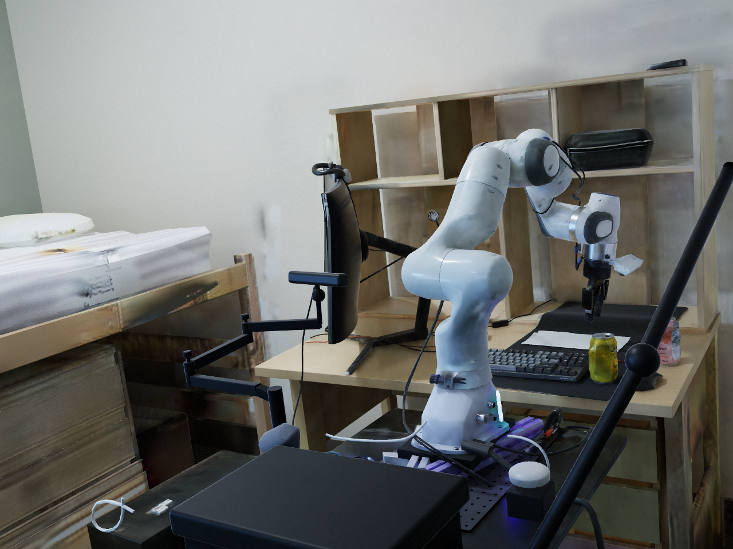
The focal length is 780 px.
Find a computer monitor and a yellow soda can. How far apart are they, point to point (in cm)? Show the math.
Computer monitor: pixel (353, 243), depth ≈ 219.8 cm
Yellow soda can: pixel (605, 374), depth ≈ 194.0 cm
Offset across the image ≈ 71.4 cm
Depth offset = 219.8 − 194.0 = 25.8 cm
Total distance = √(offset across the image² + depth offset²) = √(71.4² + 25.8²) = 75.9 cm
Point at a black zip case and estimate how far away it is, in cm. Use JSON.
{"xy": [602, 149], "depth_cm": 230.0}
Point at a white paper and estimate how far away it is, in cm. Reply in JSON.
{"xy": [571, 338], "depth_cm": 233.6}
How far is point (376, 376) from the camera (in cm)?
220.4
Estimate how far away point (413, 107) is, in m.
2.906
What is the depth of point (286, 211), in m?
3.315
